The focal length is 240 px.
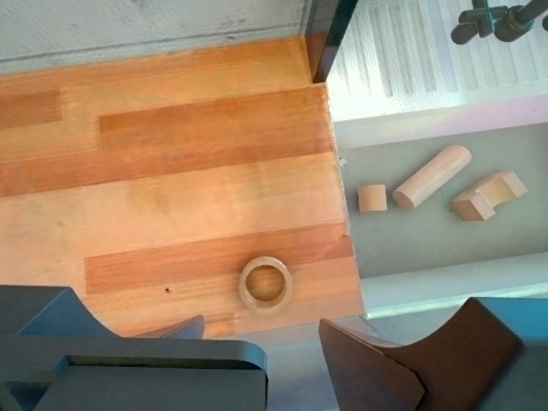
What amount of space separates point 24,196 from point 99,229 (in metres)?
0.071

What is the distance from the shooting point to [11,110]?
0.638 feet

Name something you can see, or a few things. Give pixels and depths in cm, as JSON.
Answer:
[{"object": "long pale wooden cylinder", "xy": [428, 176], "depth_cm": 28.1}, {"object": "wooden arch", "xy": [477, 194], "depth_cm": 28.0}, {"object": "short cylinder", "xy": [368, 194], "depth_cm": 27.6}, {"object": "wooden ring", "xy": [271, 306], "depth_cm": 18.1}]

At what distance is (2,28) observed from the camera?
0.158 m

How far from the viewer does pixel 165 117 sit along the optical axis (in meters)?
0.203

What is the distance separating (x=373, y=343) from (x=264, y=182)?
0.462 feet

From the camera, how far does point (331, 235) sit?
0.203 meters

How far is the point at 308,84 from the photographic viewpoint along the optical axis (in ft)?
0.699

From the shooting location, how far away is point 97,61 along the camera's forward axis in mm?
202

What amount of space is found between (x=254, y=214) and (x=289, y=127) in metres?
0.081

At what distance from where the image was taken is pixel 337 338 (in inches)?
4.66

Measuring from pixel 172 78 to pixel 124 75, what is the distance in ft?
0.138

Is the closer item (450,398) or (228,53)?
(450,398)

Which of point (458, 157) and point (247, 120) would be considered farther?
point (458, 157)

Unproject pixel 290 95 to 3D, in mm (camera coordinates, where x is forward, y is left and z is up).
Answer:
(211, -13, 97)

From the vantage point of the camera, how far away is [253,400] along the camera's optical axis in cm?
3.1

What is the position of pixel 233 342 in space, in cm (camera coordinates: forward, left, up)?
(3.6, 0.6, -2.1)
